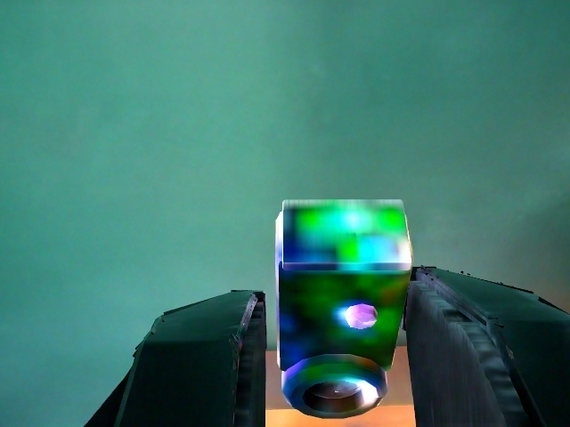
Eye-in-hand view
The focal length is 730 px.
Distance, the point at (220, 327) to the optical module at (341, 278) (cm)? about 1.8 cm
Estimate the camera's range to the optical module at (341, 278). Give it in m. about 0.069 m
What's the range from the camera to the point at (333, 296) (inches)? about 2.8 in
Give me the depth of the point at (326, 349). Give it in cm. about 7.8 cm
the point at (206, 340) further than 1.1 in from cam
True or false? true
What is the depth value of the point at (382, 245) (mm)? about 67 mm
